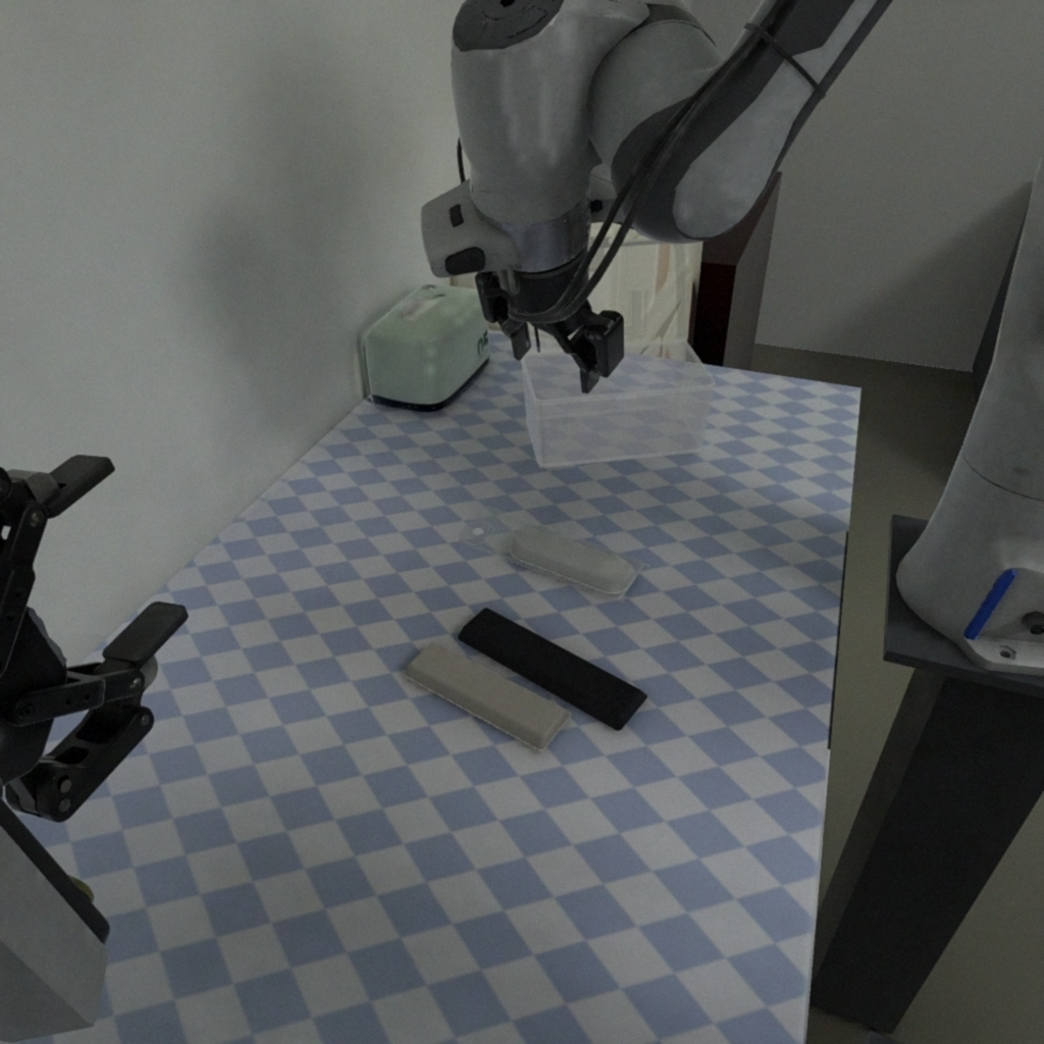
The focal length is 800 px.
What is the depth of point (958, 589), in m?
0.657
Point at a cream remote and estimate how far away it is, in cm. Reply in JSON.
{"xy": [505, 712], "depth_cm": 62.1}
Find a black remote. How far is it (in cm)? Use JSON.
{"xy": [603, 689], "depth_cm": 63.6}
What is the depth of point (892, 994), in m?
1.032
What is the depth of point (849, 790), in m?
1.397
